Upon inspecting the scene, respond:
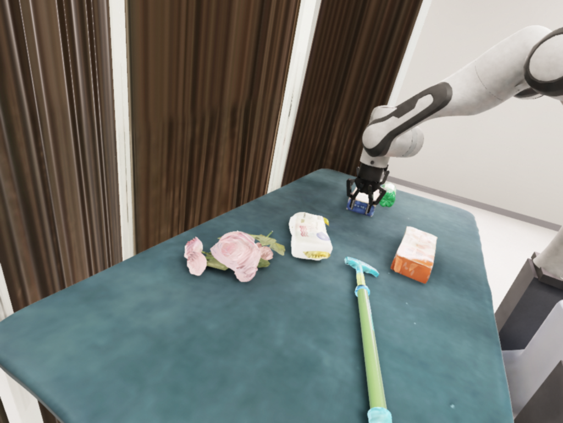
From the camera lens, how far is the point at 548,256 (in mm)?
869

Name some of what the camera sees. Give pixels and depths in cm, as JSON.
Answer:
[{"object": "orange biscuit box", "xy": [407, 264], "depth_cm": 73.8}, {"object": "pink artificial flowers", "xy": [248, 259], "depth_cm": 58.9}]

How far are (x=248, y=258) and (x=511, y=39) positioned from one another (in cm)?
65.8

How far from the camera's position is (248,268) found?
59.3 cm

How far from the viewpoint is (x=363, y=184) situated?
0.993m

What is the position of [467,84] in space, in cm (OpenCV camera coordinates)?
(39.5, -26.9, 63.6)

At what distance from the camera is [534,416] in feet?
1.926

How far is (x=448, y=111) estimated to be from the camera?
673mm

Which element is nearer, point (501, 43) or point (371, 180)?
point (501, 43)

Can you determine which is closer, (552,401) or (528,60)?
(528,60)

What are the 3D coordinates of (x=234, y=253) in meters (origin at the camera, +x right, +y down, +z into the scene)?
(-0.092, 0.082, 0.586)

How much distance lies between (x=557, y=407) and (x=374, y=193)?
778 mm

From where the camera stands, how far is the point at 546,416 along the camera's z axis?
1.799 ft

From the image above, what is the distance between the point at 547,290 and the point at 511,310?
0.121 m

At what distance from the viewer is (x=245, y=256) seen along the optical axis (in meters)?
0.589

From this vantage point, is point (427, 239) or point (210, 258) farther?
point (427, 239)

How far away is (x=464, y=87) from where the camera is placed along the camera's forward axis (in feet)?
2.100

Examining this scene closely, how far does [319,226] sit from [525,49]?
548 mm
